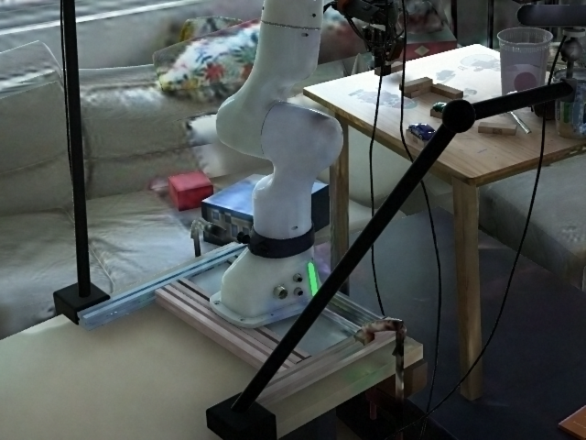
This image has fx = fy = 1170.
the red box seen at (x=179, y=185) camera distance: 3.47 meters
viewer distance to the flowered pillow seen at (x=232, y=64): 3.66 meters
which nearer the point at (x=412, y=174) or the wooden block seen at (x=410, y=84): the point at (x=412, y=174)
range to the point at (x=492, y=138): 2.36 meters
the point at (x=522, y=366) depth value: 2.58 meters
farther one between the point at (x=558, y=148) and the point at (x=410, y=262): the point at (x=410, y=262)
